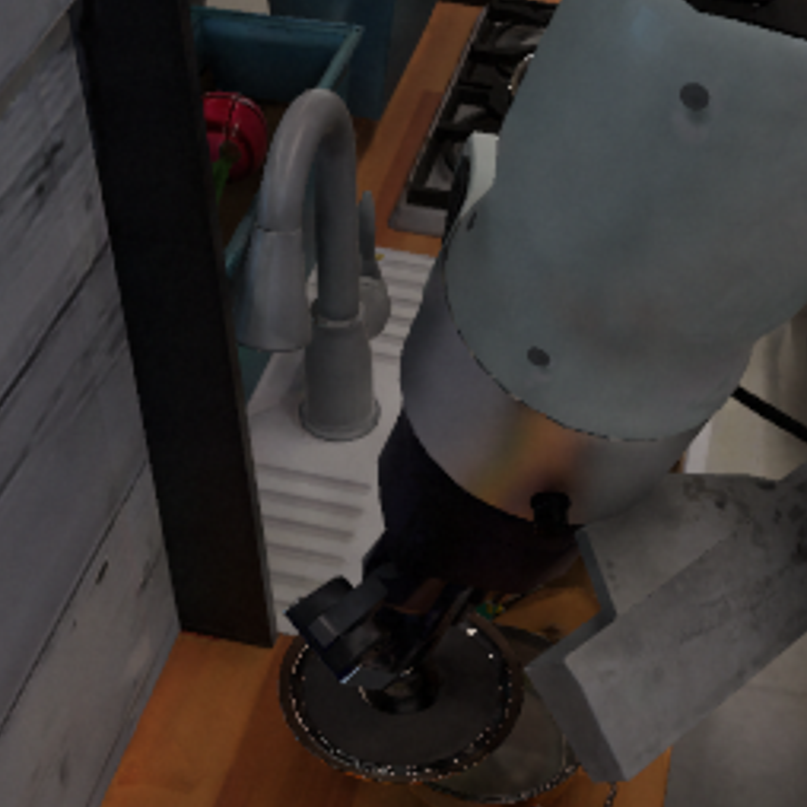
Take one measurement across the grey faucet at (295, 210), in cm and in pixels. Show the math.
Physical size ≈ 10.9 cm
Edge pixels: (295, 101), (295, 352)
Size in the image = 352 - 101 = 251 px
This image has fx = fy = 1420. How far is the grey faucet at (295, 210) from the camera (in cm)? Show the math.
Depth = focal length · physical size / size in the image = 1420 · 10.9 / 251 = 61.7 cm
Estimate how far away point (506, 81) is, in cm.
104.5
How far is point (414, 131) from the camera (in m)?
1.022
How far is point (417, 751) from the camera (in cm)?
56.2
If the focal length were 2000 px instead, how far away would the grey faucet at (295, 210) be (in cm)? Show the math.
Depth = focal length · physical size / size in the image = 2000 · 10.9 / 251 = 86.9 cm
